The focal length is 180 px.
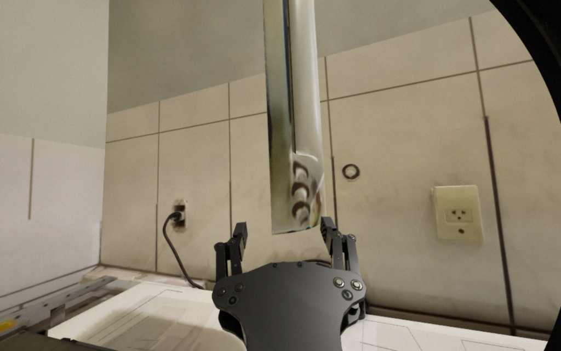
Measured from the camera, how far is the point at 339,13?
1.621 feet

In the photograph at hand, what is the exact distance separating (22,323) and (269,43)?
880mm

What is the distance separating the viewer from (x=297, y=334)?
0.083m

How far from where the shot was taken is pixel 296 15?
0.218 metres

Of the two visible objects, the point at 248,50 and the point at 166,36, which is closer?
the point at 248,50

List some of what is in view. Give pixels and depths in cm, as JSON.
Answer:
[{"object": "dark cord", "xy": [176, 214], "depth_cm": 58.6}, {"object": "beige cover", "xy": [301, 133], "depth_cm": 20.7}]

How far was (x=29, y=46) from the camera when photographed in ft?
1.970

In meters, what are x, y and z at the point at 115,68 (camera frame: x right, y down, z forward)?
(-0.744, -0.480, 0.793)

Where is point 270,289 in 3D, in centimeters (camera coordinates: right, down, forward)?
(-0.6, 6.6, 10.3)

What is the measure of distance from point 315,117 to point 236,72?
491 mm

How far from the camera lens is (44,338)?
253 mm

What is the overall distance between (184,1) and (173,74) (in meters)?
0.289

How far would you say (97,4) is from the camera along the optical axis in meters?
0.789

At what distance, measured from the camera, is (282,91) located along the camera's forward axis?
0.582 ft

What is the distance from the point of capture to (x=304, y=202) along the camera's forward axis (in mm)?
193

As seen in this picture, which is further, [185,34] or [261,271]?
[185,34]

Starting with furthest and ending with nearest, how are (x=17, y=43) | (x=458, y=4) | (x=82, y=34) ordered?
(x=82, y=34) > (x=17, y=43) > (x=458, y=4)

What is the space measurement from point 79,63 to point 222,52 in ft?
2.049
